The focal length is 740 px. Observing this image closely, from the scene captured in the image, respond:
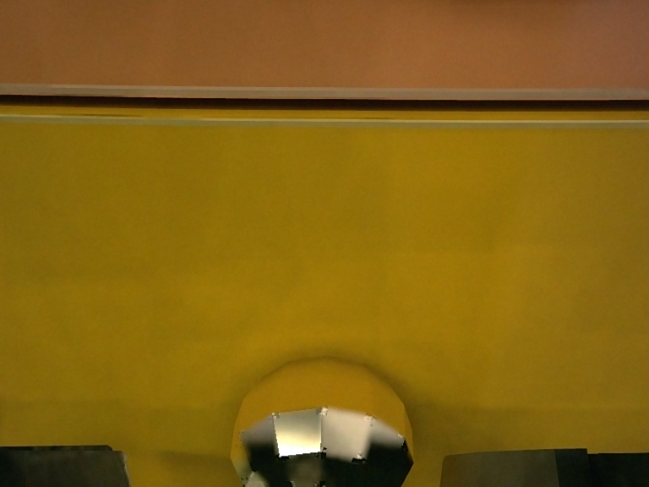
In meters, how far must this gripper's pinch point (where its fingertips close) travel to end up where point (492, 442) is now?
0.03

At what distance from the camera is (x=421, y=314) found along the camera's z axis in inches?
3.19

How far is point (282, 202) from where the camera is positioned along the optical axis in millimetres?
71

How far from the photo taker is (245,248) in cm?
7.5

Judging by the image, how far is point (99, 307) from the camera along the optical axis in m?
0.08

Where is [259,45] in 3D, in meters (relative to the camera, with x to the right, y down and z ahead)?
(-0.005, -0.016, 0.061)

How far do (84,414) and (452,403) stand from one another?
0.156 feet

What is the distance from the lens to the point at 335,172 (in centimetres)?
6.9

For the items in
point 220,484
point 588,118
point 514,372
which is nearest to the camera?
point 588,118

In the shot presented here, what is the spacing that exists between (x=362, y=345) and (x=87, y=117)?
0.04m

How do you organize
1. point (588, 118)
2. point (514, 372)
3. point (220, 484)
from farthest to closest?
1. point (220, 484)
2. point (514, 372)
3. point (588, 118)

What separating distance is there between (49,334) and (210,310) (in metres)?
0.02

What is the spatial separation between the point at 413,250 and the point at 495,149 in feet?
0.05

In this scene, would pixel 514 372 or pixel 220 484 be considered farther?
pixel 220 484

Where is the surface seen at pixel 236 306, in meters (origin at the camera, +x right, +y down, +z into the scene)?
(-0.010, 0.007, 0.081)

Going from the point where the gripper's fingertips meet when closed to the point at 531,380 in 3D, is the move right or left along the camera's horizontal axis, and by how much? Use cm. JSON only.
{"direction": "right", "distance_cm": 2.9}

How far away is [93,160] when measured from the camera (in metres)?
0.07

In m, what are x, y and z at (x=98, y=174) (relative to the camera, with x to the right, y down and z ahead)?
(-0.021, -0.006, 0.070)

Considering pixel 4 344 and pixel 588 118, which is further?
pixel 4 344

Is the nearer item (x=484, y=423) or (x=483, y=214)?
(x=483, y=214)

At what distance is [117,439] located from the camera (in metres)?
0.10

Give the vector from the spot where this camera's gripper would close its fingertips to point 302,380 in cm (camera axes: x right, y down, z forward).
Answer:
(0.2, -0.8, -0.9)

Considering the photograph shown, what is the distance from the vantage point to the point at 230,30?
0.06 metres

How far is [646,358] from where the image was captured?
86 millimetres

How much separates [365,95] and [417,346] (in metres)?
0.03

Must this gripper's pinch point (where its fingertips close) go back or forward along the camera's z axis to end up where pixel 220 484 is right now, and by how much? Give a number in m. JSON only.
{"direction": "forward", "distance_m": 0.019}
